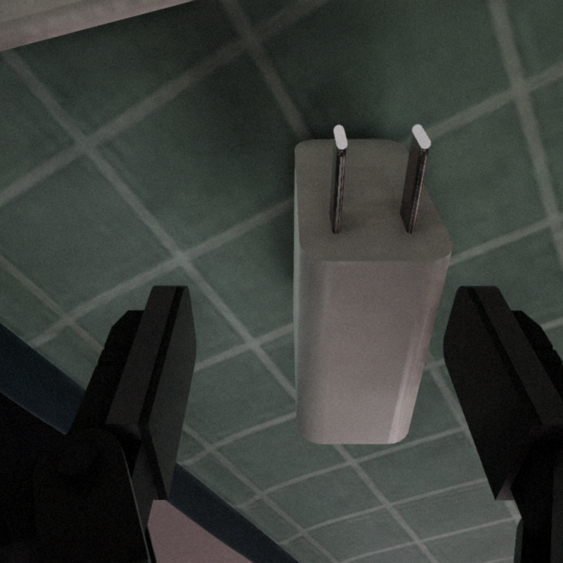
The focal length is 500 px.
### Tell me the distance from the viewpoint to the white charger near <382, 330>. Round it.
About 9 cm from the camera.

### Which of the spot at pixel <399, 472> and the spot at pixel <244, 320> is at the greater distance from the camera?
I think the spot at pixel <399, 472>.

### how far between the white charger near <382, 330> and the spot at pixel <141, 362>
Round it.
roughly 4 cm

### From the camera, how far is the spot at pixel <141, 362>? Round it.
9 cm from the camera.

### Can you tell how far the spot at pixel <134, 433> is from the camera? Round it.
Depth: 8 cm.

### Range to the spot at pixel <536, 561>? Round it.
8 cm from the camera.

### please estimate depth for the spot at pixel <82, 525>
Round it.
About 6 cm from the camera.

